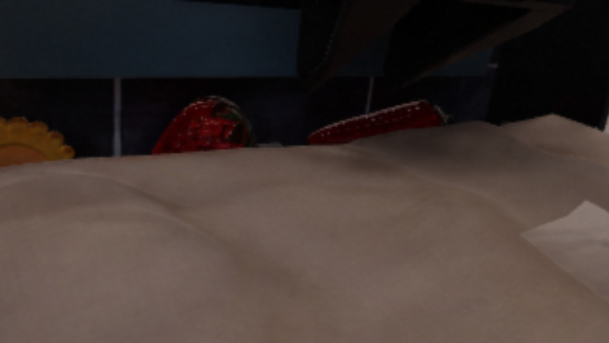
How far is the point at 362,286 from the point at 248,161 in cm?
7.4

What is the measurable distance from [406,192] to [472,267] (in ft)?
0.132

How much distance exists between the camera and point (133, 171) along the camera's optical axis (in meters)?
0.171

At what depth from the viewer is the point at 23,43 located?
0.189 meters

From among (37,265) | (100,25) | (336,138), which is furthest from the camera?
(336,138)

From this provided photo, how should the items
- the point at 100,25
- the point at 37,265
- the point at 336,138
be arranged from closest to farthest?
the point at 37,265 → the point at 100,25 → the point at 336,138

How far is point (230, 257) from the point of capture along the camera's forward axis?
11.6 centimetres

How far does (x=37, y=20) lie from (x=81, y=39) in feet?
0.043

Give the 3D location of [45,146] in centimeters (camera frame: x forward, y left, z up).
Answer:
(20.8, 8.6, 0.9)

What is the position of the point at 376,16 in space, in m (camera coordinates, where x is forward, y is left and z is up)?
(0.157, -0.021, 0.045)

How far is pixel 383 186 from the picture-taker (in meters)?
0.171

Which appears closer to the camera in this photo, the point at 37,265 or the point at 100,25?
the point at 37,265

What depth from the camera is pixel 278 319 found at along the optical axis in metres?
0.106

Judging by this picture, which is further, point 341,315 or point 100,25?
point 100,25

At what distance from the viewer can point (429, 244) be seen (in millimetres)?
138

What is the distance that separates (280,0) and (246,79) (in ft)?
0.196

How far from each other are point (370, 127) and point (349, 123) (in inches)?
0.45

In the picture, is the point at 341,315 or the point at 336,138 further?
the point at 336,138

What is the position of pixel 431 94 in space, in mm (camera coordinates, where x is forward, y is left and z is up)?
(340, -82, 49)

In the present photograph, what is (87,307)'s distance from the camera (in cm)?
9.5

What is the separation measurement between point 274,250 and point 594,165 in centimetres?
14.2

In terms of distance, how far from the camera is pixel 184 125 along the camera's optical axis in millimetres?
241

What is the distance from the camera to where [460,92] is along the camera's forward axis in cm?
35.2
